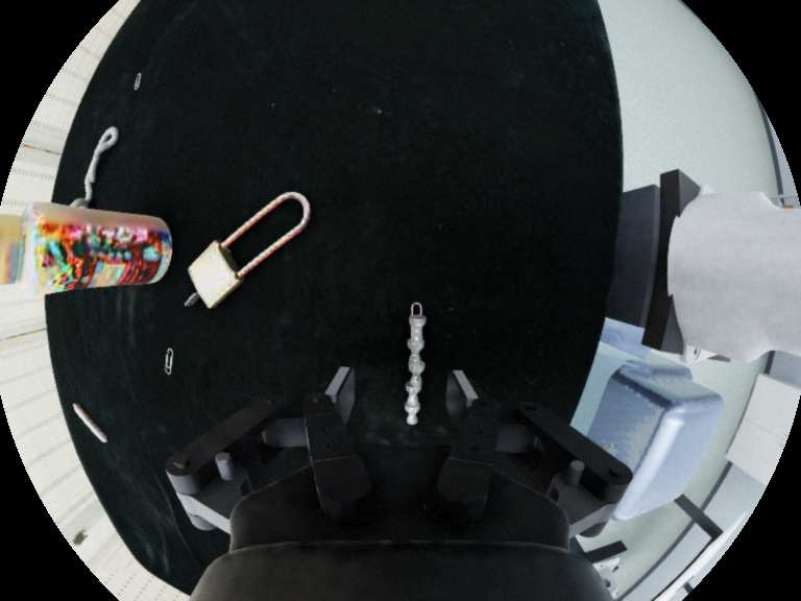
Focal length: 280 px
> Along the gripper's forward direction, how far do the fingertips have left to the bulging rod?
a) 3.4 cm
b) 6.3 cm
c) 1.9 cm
a)
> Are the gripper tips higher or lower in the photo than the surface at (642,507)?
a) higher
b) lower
a)
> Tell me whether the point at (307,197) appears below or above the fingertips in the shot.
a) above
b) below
a)
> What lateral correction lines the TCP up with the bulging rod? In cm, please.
Right 0.9 cm.
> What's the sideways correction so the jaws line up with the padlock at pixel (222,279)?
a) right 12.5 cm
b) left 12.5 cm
b)
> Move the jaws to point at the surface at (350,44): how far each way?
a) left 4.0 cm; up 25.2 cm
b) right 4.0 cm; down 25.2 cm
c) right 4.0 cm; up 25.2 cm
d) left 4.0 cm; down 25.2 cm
a)
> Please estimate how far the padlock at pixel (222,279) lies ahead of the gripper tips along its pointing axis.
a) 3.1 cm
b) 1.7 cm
a)
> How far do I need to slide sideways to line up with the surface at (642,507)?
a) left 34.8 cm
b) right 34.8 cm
b)
